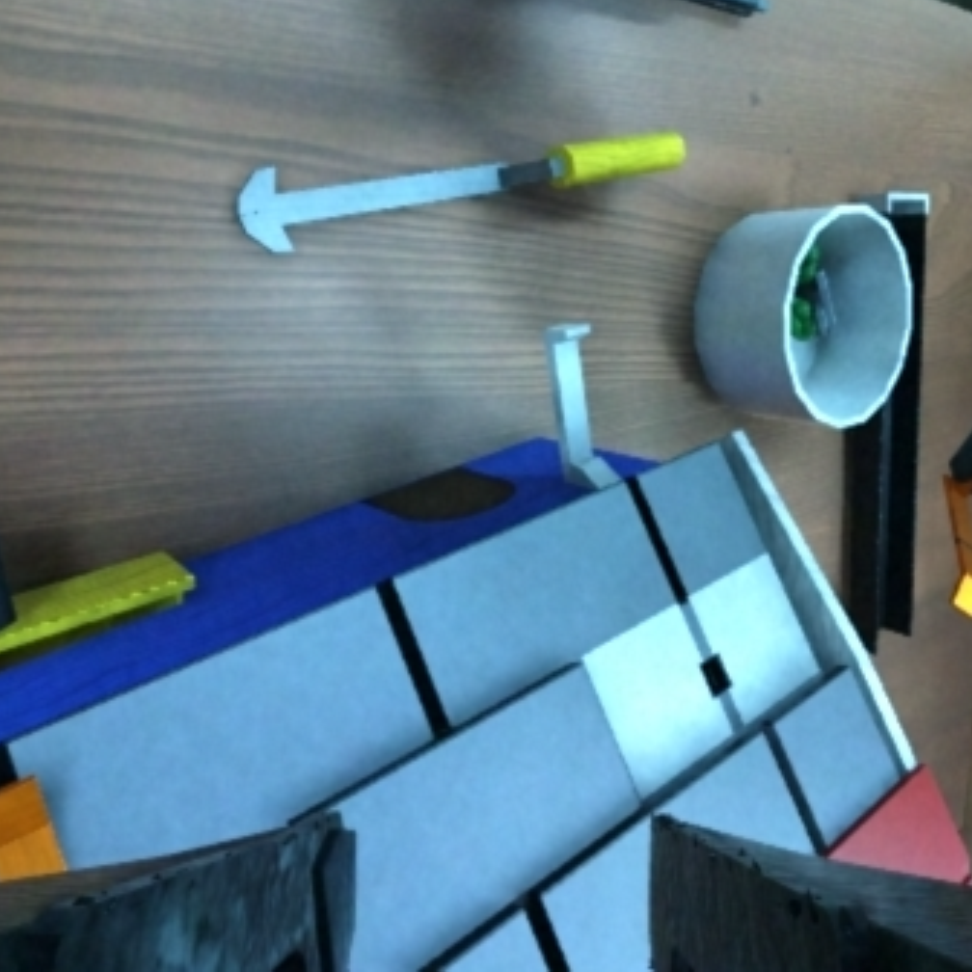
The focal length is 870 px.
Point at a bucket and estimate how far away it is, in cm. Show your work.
Position in the image: (739, 357)
Endpoints: (802, 208), (802, 421)
Size in pixels = 421 − 208 = 213 px
Actual size ≈ 13.4 cm
Distance from the camera = focal length × actual size ÷ size in pixels = 870 × 13.4 ÷ 213 = 54.7 cm
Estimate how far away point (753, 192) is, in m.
0.601
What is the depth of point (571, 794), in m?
0.285
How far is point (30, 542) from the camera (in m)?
0.351
